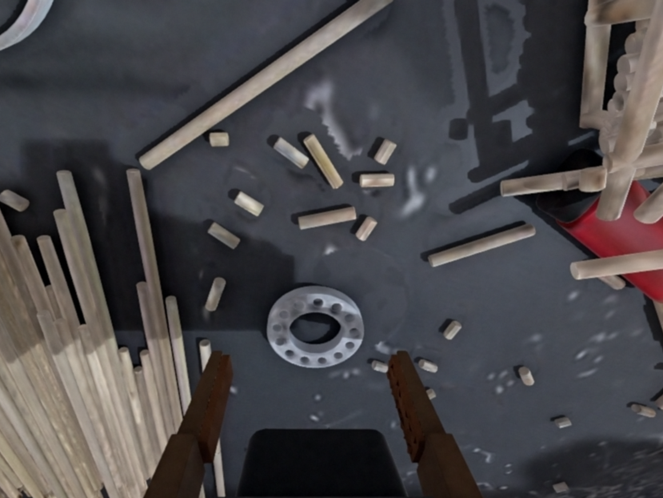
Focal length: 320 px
Question: From the jaws, how far left or right is the long wooden stick located at (201, 125)?
1. left by 3.5cm
2. right by 3.5cm
Answer: 1. left by 3.5cm

Question: From the wrist cam's point of view, where is pixel (160, 371) relative to the gripper's aim, horizontally and vertically?
1. right by 7.3cm and down by 2.7cm
2. left by 7.3cm and down by 2.7cm
3. left by 7.3cm and up by 2.7cm
4. right by 7.3cm and up by 2.7cm
Answer: 2. left by 7.3cm and down by 2.7cm

Question: Does the end effector need a leftward or rightward shift to align with pixel (21, 356)?
1. right
2. left
Answer: 2. left

Question: how far forward must the claw go to be level with pixel (160, 371)
I need it in centimetres.
Answer: 1.9cm

Question: how far till the fingertips are even with the long wooden stick located at (201, 125)
I need it in centimetres.
Answer: 2.0cm

